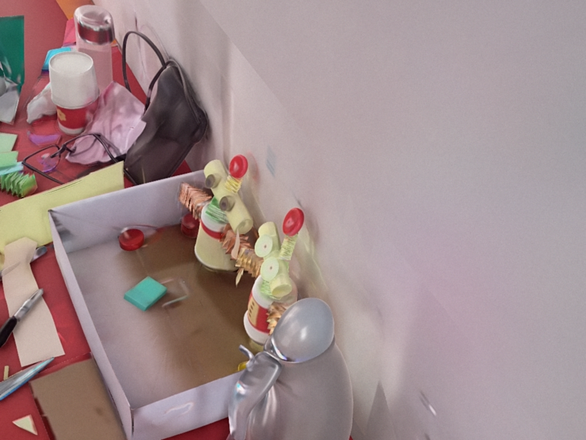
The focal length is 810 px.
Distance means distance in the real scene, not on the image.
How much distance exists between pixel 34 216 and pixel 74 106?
0.823 feet

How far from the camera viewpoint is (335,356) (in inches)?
32.61

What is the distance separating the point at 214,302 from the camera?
1.146m

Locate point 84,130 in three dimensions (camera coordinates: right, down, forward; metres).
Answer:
(-0.364, -0.156, 1.407)

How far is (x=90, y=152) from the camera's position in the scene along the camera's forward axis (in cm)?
136.1

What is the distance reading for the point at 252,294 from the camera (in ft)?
3.369

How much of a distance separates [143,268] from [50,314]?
0.148 m

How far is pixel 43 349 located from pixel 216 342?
227 mm

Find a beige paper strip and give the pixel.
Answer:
[42,340]

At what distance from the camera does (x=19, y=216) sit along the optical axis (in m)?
1.191

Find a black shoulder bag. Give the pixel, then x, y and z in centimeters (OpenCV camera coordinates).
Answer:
(173,126), at (-18.6, -14.5, 125.8)

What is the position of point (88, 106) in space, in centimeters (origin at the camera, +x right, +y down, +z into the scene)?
(-35.0, -19.5, 138.4)

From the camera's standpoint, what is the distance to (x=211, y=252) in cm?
115.3

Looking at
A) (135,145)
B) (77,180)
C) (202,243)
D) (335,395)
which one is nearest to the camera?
(335,395)

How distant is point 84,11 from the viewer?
1402 millimetres

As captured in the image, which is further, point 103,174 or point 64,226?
point 103,174

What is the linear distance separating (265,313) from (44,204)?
0.415 m

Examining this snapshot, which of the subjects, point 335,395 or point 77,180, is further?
point 77,180

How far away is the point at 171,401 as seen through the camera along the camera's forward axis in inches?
36.64
